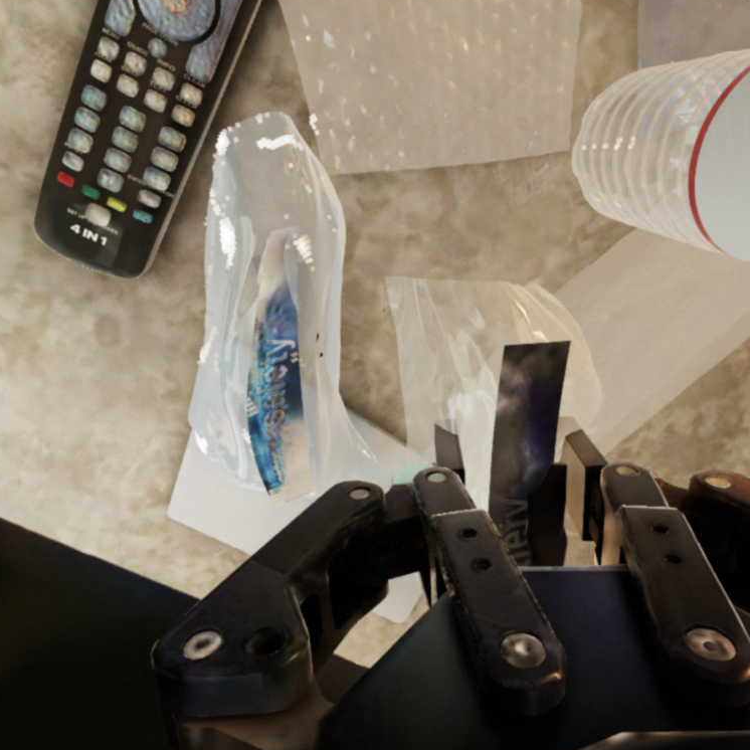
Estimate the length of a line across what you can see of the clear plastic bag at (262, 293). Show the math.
Physical size ≈ 14.9 cm
Opposite edges: (239, 122), (291, 500)
Size in pixels = √((291 - 239)² + (500 - 122)²) = 382 px
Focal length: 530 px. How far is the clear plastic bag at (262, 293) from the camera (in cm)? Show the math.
Depth = focal length · physical size / size in pixels = 530 · 14.9 / 382 = 20.7 cm
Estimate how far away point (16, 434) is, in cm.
27.0
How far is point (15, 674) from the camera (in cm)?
14.2
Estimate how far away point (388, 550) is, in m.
0.125
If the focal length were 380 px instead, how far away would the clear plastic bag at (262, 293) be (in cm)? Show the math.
Depth = focal length · physical size / size in pixels = 380 · 14.9 / 382 = 14.8 cm
